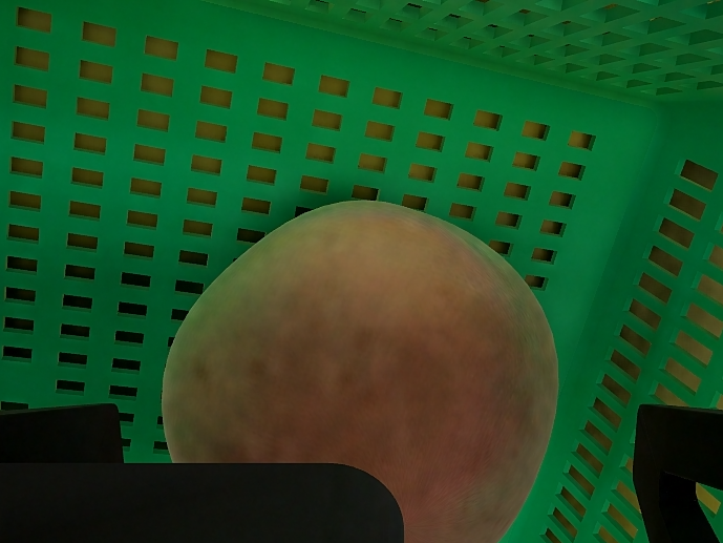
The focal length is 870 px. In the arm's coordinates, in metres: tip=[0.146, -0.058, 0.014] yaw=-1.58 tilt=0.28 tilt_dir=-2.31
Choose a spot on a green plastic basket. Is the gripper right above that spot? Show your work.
Green plastic basket: at (644, 87)
Where the gripper would land: (326, 275)
Error right in the image ≈ 0.068 m
Error up in the image ≈ 0.045 m
Image right, in the arm's axes = (cos(yaw), sin(yaw)) = (cos(-1.58), sin(-1.58)) = (-0.009, -1.000)
Image up, in the arm's axes = (-sin(yaw), cos(yaw)) = (1.000, -0.009)
Move = error right · image right + error up · image up = 0.068 · (-0.009, -1.000) + 0.045 · (1.000, -0.009) = (0.044, -0.068) m
New position = tip + move = (0.146, -0.058) + (0.044, -0.068) = (0.190, -0.126) m
Length of the move = √(0.044² + (-0.068)²) = 0.081 m
Lined up (within 0.02 m)? 0.081 ≥ 0.02, so no
